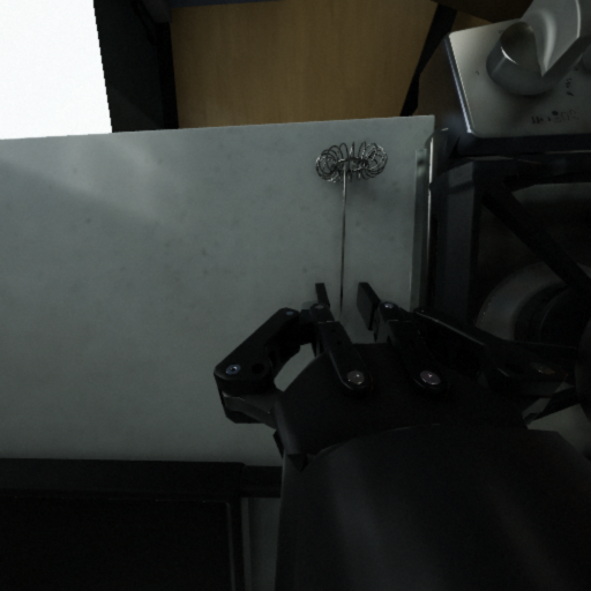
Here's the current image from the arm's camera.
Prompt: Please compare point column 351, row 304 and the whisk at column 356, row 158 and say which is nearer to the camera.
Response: The whisk at column 356, row 158 is closer.

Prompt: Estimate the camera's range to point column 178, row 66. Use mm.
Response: The depth is 977 millimetres.

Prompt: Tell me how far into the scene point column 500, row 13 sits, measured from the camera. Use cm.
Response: The depth is 30.6 centimetres.

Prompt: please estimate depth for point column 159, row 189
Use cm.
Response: I'd estimate 18.0 centimetres.

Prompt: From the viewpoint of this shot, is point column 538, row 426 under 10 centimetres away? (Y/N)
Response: N

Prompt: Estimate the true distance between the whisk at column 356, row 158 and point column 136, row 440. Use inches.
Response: My estimate is 12.7 inches.

